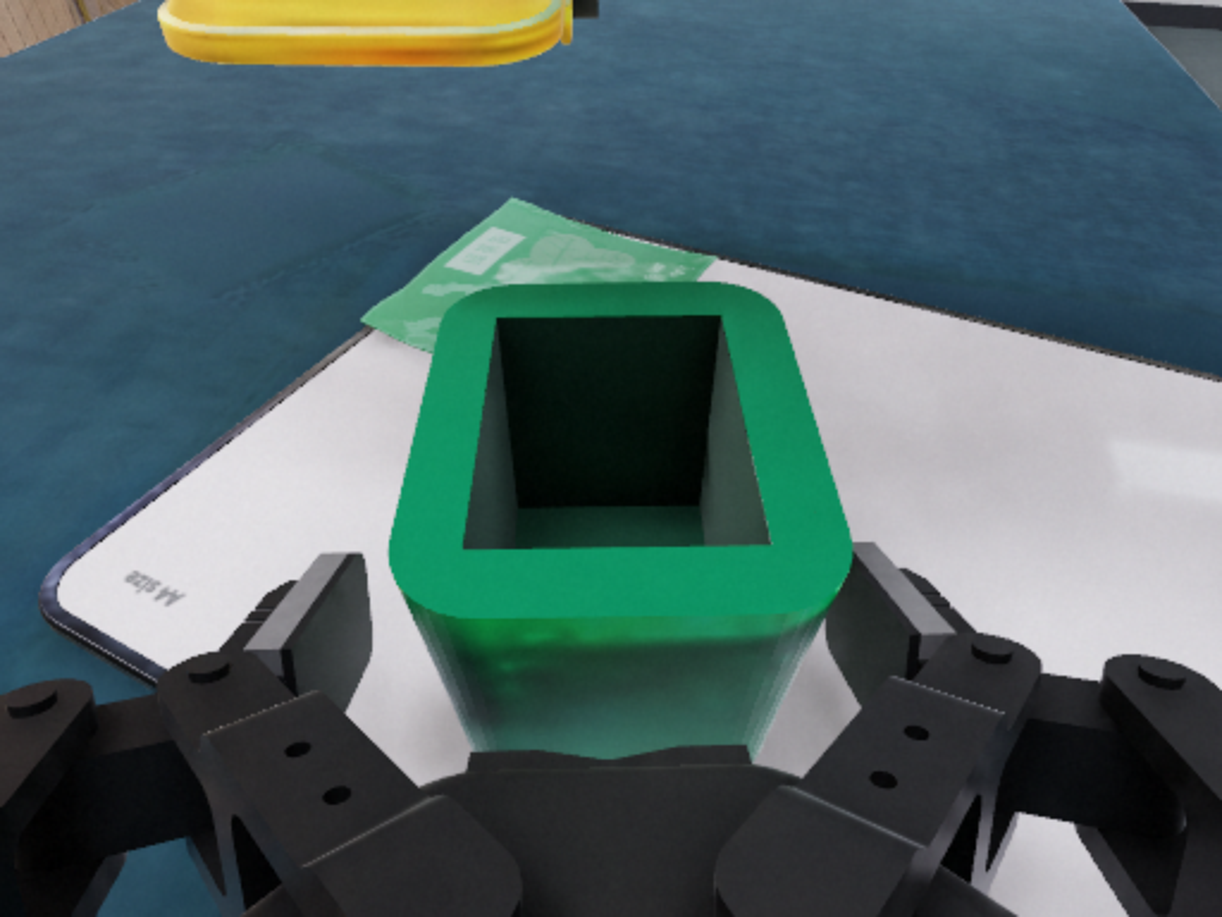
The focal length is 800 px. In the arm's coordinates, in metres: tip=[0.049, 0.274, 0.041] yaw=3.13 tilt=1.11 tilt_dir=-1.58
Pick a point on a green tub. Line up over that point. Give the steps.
Green tub: at (595, 500)
Going straight down, the gripper lands at: (600, 639)
Error right in the picture ≈ 0.000 m
Error up in the picture ≈ 0.038 m
Picture right, in the arm's axes = (cos(yaw), sin(yaw)) = (cos(3.13), sin(3.13)) = (-1.000, 0.012)
Picture up, in the arm's axes = (-sin(yaw), cos(yaw)) = (-0.012, -1.000)
Move = error right * picture right + error up * picture up = 0.000 * (-1.000, 0.012) + 0.038 * (-0.012, -1.000) = (0.000, -0.038) m
New position = tip + move = (0.049, 0.274) + (0.000, -0.038) = (0.049, 0.236) m
Distance to move = sqrt(0.000^2 + (-0.038)^2) = 0.038 m
Lined up before the move (within 0.02 m)? 0.038 >= 0.02, so no
